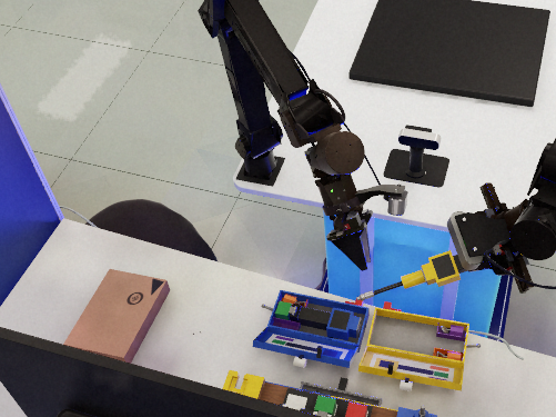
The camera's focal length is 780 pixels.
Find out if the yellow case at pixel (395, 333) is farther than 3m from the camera nope
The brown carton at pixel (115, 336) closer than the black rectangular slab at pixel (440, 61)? yep
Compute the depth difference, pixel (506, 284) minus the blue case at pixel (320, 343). roughly 0.76m
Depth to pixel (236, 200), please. roughly 2.52m
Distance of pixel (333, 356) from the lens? roughly 1.23m
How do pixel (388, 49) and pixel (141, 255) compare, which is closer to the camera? pixel (141, 255)
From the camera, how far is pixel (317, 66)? roughly 1.76m
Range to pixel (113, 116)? roughly 2.84m
